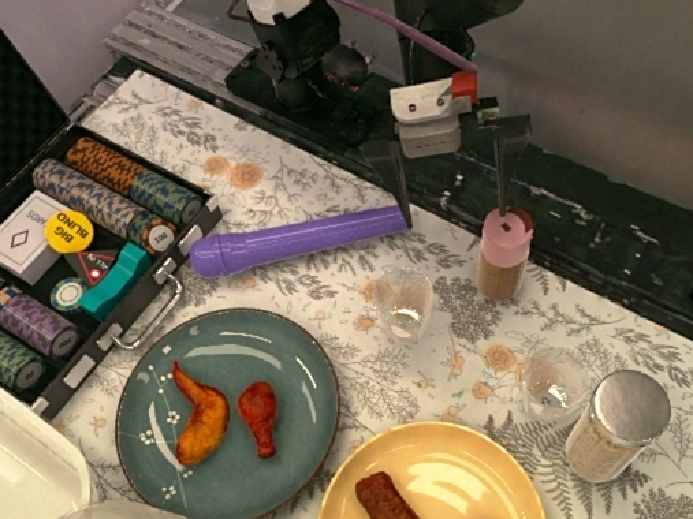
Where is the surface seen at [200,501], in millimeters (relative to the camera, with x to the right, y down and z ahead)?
(-133, 222, 663)

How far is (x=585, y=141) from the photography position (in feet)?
2.764

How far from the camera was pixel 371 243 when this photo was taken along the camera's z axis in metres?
0.798

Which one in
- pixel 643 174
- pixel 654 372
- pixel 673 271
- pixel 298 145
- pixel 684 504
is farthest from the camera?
pixel 298 145

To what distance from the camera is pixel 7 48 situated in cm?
79.0

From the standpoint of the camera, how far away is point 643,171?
2.668 feet

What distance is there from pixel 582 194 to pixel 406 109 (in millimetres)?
379

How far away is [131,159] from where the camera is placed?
0.856m

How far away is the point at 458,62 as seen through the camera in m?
0.469

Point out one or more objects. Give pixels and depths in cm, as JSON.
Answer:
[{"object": "pink capped shaker bottle", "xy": [509, 286], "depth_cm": 71.6}, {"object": "clear cup", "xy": [399, 316], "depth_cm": 74.3}, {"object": "purple cylinder", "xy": [284, 241], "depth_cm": 77.0}]

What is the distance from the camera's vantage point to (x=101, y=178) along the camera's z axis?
2.749 ft

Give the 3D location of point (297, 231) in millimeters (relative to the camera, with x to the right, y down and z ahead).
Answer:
(-52, -30, 773)

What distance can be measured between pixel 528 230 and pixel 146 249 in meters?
0.405

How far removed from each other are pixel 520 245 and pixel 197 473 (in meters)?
0.369

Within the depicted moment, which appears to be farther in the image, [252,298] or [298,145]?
[298,145]

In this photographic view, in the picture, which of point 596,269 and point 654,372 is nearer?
point 654,372

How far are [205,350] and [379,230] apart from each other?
0.727 feet

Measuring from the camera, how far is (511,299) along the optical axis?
74.6 centimetres
